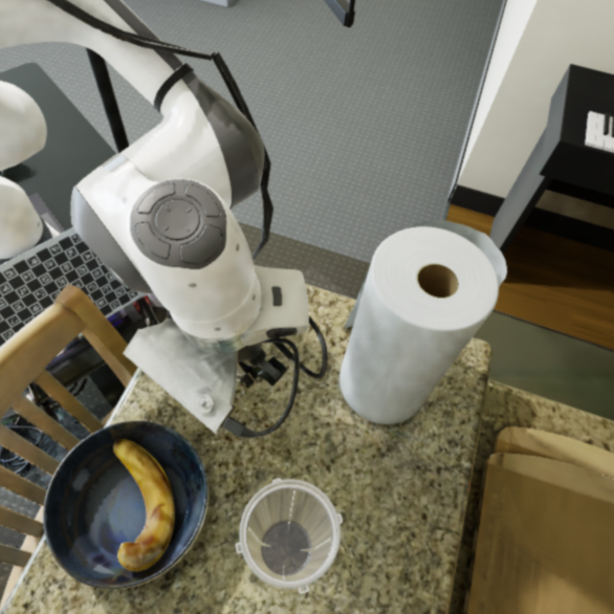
(1) Give me the range from the camera to the ripe banana near (146, 542).
(1) 0.579 metres
(2) 0.343 metres
Solution: 1
(2) What's the depth of the white paper towel roll near (415, 330) in this frame?
(1) 0.495 metres
(2) 0.696 metres
(3) 0.352 metres
Solution: 1
(3) Find the distance between the clear plastic container near (303, 546) and the camera.
(1) 2.796 metres
(2) 0.632 metres
(3) 5.881 metres
(4) 1.329 metres
Solution: 2
(4) Estimate how far the clear plastic container near (303, 546) lies from the ripe banana near (146, 542) in the physical scene.
(1) 1.581 metres
(2) 0.778 metres
(3) 0.188 metres
(4) 0.383 metres
Solution: 3
(5) What depth does the camera see point (214, 294) at?
(1) 0.810 metres
(2) 0.395 metres
Solution: 2
(6) Compute the depth of point (329, 158) in camera coordinates.
(1) 2.371 metres
(2) 17.788 metres
(3) 9.087 metres
(4) 4.642 metres
Solution: 1
(7) Which of the two, point (542, 72) or point (334, 180), is further from the camera?
(1) point (334, 180)
(2) point (542, 72)
Solution: 1
